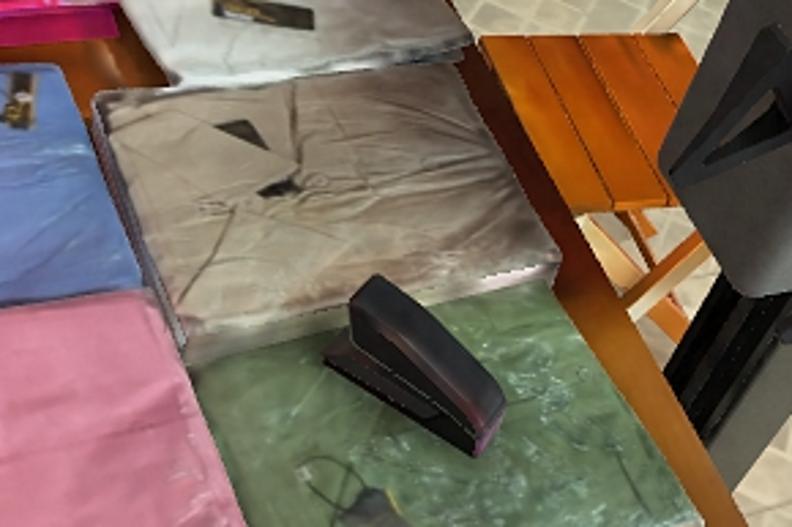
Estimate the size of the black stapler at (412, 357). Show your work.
True span: about 12.2 cm
Edges: (349, 318), (502, 414)
Span in the image = sqrt((502 - 349)^2 + (414 - 318)^2) = 181 px
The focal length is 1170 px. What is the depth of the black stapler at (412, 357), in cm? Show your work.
Depth = focal length * true span / span in the image = 1170 * 12.2 / 181 = 78.9 cm
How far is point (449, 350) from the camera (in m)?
0.78
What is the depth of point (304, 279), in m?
0.83
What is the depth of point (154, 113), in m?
0.91
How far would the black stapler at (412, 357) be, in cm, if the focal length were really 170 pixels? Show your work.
Depth = focal length * true span / span in the image = 170 * 12.2 / 181 = 11.5 cm
